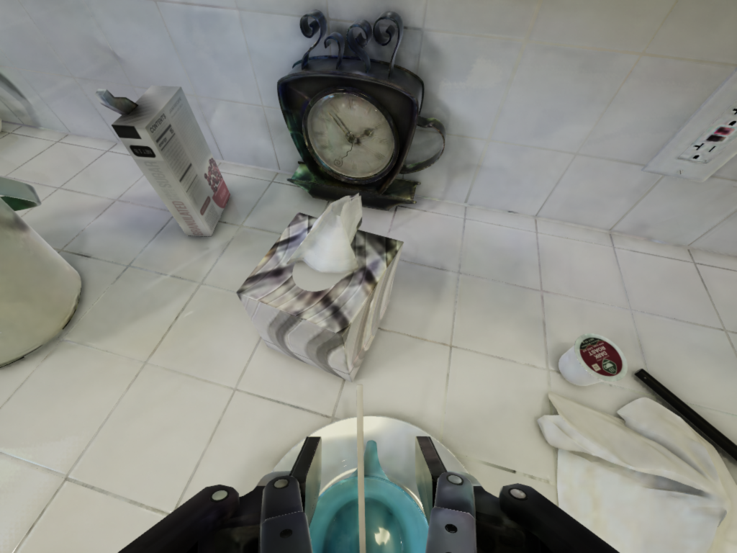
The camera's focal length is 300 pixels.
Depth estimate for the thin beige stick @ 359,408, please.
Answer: approx. 21.5 centimeters
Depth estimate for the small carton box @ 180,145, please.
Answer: approx. 36.6 centimeters
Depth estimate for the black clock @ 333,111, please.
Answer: approx. 37.7 centimeters
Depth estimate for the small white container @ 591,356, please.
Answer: approx. 30.4 centimeters
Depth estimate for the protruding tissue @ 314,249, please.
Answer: approx. 24.8 centimeters
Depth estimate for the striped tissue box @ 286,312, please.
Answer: approx. 23.3 centimeters
